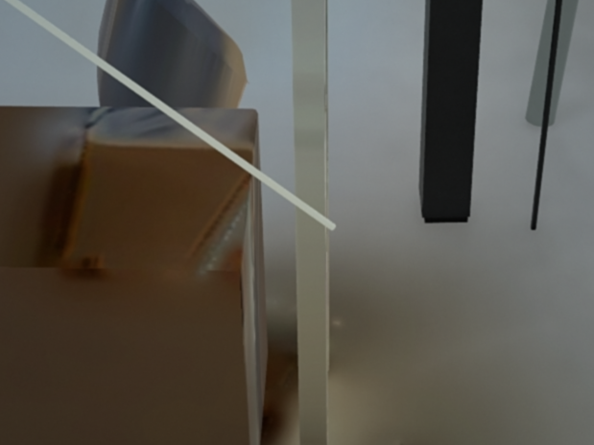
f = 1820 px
Of the brown box at [76, 247] and pixel [469, 103], the lower depth value goes to the brown box at [76, 247].
The estimated depth of pixel [194, 292] from the camera is 3.9 ft.
Pixel [101, 278] appears at a camera distance of 3.9 ft.
Seen from the camera, pixel [242, 74] lies at a depth of 4.4 ft.
Seen from the camera, pixel [195, 294] lies at a depth of 3.9 ft.
The segment joining pixel [222, 183] and the brown box at [76, 247] has a length of 0.4 ft.
The picture puts pixel [21, 371] at a depth of 4.1 ft.
The camera is separated from pixel [222, 183] by 4.1 ft.
